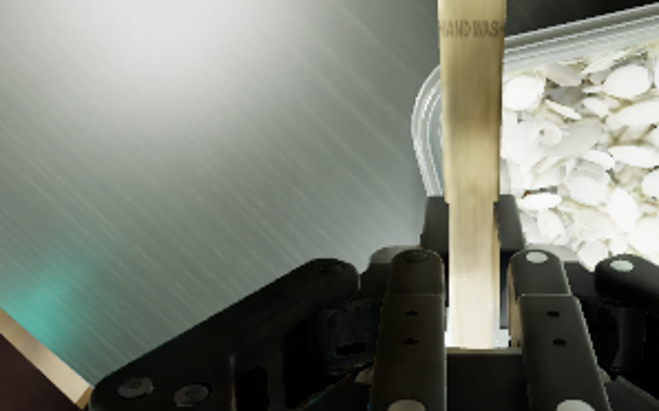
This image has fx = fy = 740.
How far does the camera sit from the wooden spoon at (476, 56)?
Answer:
roughly 18.3 centimetres
How far does the camera sit from point (270, 124)?
Answer:
roughly 31.4 centimetres
How far does the camera sit from point (522, 27)?
Answer:
roughly 27.6 centimetres
